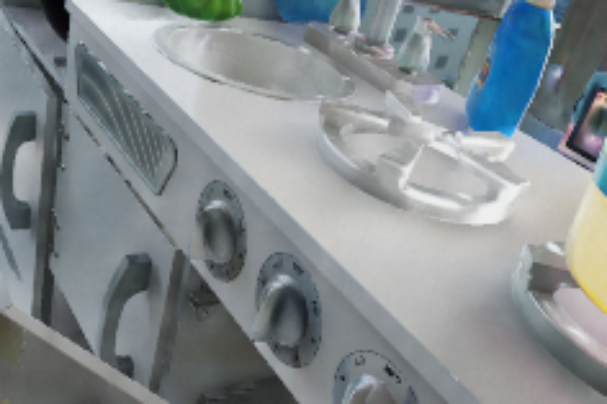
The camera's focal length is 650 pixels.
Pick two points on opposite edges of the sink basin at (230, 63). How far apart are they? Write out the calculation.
Physical size: about 16.2 cm
Edge pixels: (152, 37), (356, 88)
Apparent size = sqrt((356 - 152)^2 + (88 - 37)^2) = 210 px
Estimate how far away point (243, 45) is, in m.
0.583
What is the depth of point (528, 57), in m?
0.485
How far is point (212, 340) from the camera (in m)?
0.489
